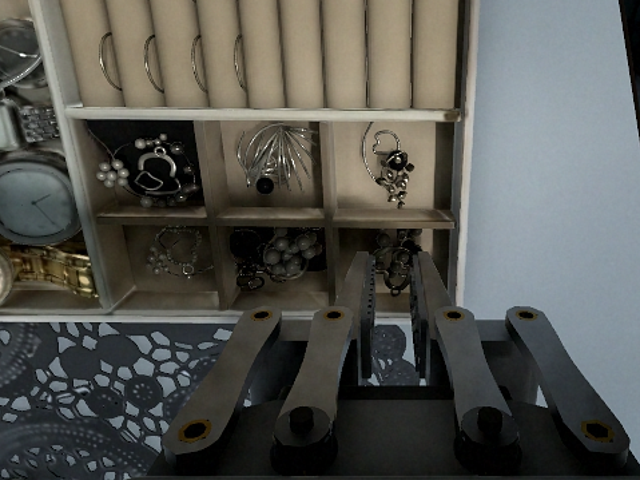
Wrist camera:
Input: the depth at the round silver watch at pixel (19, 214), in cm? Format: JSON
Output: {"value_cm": 20.4}
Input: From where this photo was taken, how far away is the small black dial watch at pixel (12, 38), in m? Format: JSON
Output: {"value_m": 0.186}
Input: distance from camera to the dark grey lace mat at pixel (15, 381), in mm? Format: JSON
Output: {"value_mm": 264}
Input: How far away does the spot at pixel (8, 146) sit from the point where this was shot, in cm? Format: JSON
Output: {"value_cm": 20.1}
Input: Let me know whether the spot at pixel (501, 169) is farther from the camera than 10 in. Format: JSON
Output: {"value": false}
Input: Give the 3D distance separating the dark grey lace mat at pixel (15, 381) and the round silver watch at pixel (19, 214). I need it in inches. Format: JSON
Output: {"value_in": 4.3}
